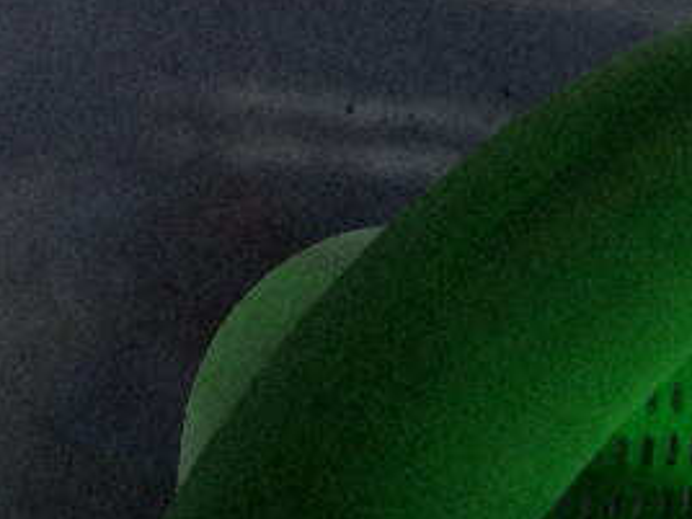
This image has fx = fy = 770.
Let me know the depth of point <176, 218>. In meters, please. Its depth is about 0.193 meters.
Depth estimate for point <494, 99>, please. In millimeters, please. Roughly 235 millimeters from the viewpoint.
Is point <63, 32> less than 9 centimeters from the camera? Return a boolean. false
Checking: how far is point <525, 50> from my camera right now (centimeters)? 23.8 centimeters.
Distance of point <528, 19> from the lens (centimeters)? I'd say 23.7 centimeters.
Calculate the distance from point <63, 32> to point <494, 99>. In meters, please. It's about 0.127 meters.
